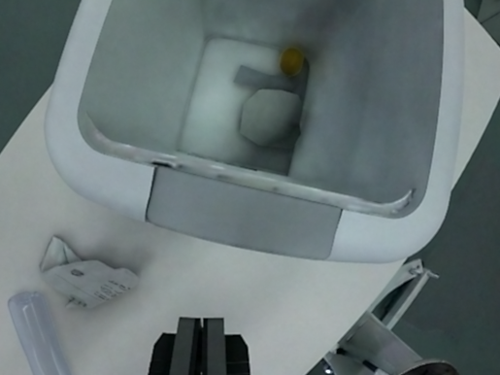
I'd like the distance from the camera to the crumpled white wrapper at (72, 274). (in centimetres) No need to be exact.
43 cm
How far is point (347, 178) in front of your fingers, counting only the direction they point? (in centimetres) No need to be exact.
15 cm
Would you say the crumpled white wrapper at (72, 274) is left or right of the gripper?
left
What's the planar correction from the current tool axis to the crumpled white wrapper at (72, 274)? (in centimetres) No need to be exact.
left: 21 cm, down: 24 cm
